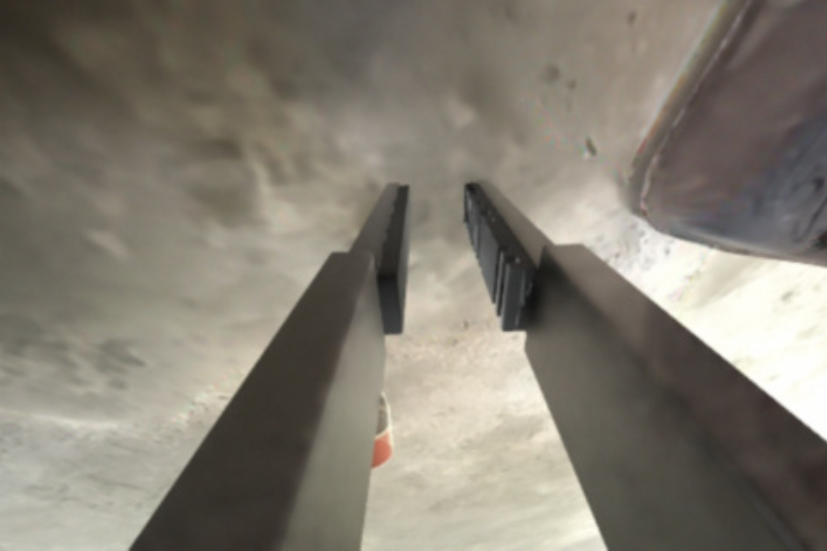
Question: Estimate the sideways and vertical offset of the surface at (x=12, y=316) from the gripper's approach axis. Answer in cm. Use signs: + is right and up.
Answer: (-25.7, -8.7)

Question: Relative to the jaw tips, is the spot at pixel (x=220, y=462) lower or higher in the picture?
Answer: lower

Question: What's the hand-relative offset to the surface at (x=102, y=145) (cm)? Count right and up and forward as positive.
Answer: (-15.9, 0.9, 6.9)

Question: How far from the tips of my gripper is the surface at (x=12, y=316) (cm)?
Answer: 27.8

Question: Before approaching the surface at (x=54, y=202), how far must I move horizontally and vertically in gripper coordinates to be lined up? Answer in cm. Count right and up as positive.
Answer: (-19.5, -1.8)

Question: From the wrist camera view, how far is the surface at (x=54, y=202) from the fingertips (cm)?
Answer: 20.6

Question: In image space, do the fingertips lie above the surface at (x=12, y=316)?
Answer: yes

